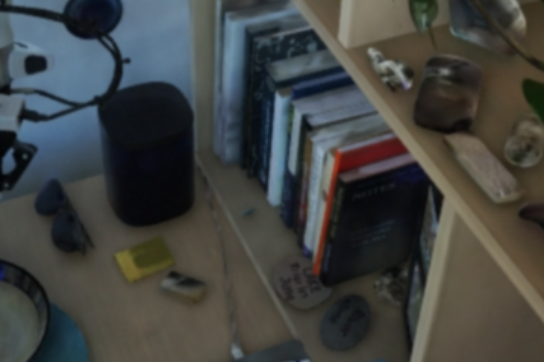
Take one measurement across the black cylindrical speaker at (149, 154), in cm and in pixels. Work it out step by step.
Physical size ≈ 19.6 cm
Endpoints: (142, 83), (157, 223)
Size in the image = √((157 - 142)² + (223 - 83)²) = 141 px
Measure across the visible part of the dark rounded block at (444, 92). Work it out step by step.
Physical size ≈ 5.0 cm
Endpoints: (420, 87), (477, 101)
Size in the image = √((477 - 420)² + (101 - 87)²) = 59 px
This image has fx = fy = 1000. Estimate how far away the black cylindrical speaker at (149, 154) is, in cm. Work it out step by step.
Depth = focal length × physical size / size in the image = 1000 × 19.6 / 141 = 139.0 cm
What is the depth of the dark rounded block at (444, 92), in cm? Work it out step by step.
Depth = focal length × physical size / size in the image = 1000 × 5.0 / 59 = 84.7 cm
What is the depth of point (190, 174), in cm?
137.6
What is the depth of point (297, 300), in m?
1.29
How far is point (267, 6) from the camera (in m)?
1.33
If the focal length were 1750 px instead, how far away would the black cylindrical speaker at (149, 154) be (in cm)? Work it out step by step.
Depth = focal length × physical size / size in the image = 1750 × 19.6 / 141 = 243.3 cm
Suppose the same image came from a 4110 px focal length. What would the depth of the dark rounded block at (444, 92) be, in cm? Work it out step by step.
Depth = focal length × physical size / size in the image = 4110 × 5.0 / 59 = 348.3 cm
